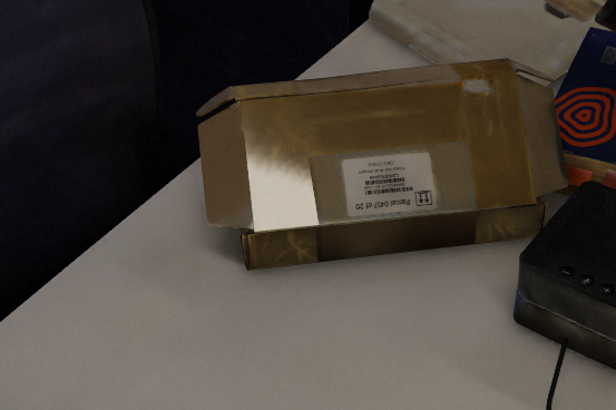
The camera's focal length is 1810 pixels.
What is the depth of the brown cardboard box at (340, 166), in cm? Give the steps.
Real size ≈ 31.2 cm
Endpoints: (202, 182), (561, 141)
Size in pixels = √((561 - 202)² + (182 - 141)²) = 361 px
Distance = focal length × real size / size in pixels = 1810 × 31.2 / 361 = 156.4 cm
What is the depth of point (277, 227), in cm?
152.3
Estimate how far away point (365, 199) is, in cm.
153.1
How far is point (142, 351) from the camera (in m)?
1.499
